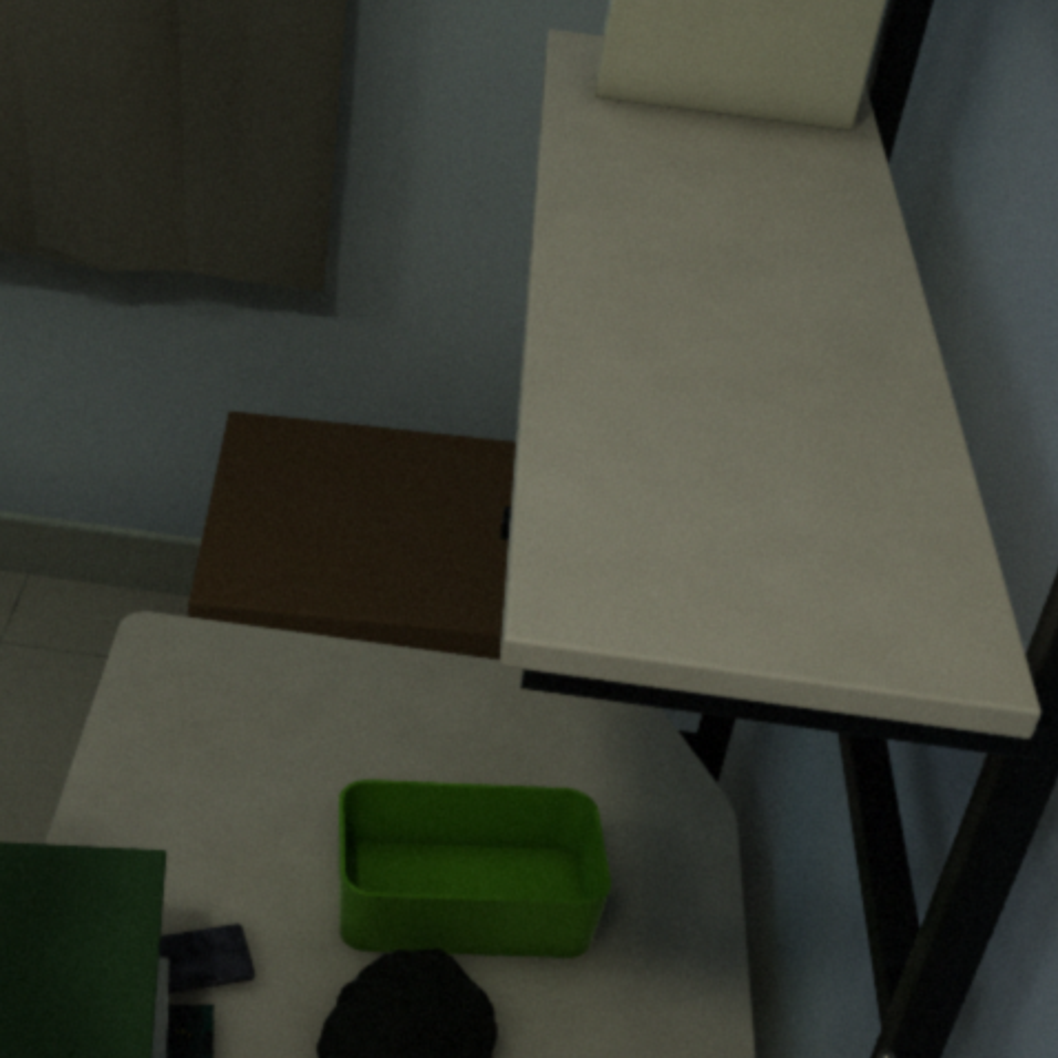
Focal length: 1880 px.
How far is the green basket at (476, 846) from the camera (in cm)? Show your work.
Actual span ≈ 17.8 cm
Opposite edges: (338, 864), (608, 874)
Span in pixels = sqrt((608 - 338)^2 + (874 - 864)^2) = 270 px
Depth = focal length * actual span / span in pixels = 1880 * 17.8 / 270 = 123.9 cm
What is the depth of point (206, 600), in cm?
203.9
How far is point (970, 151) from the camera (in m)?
1.049
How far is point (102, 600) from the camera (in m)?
2.545
